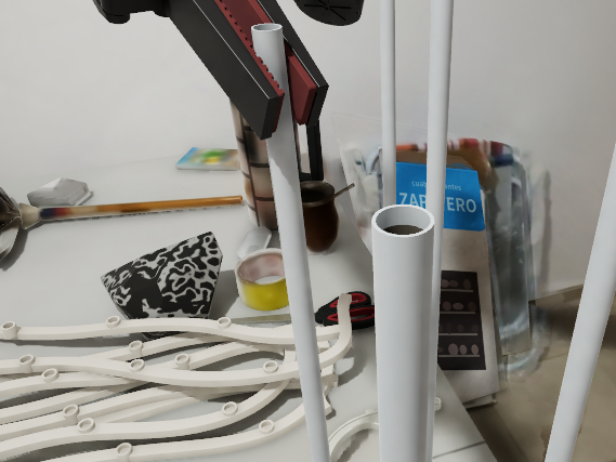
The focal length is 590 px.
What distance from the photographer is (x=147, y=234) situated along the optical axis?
3.500ft

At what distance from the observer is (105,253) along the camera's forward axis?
1.025 meters

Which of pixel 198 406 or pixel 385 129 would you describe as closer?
pixel 385 129

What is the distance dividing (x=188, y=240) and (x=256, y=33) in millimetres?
642

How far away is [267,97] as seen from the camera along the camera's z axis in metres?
0.214

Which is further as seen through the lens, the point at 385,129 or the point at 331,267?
the point at 331,267

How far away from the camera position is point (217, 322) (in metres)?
0.746

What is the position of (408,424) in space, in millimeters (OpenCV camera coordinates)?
(22, 42, 124)

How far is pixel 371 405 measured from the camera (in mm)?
689

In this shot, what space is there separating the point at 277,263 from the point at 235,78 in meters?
0.694

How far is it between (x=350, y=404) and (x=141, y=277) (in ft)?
1.072

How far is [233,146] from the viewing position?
135.6cm

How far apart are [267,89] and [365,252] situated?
75.7 cm

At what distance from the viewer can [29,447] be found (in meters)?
0.655

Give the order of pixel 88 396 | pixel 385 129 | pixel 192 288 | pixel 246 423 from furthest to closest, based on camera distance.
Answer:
pixel 192 288 > pixel 88 396 > pixel 246 423 > pixel 385 129

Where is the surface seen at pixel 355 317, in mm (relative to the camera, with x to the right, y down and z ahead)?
(69, 123, 826)

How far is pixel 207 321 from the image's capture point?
761mm

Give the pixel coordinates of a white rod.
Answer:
[405, 319]
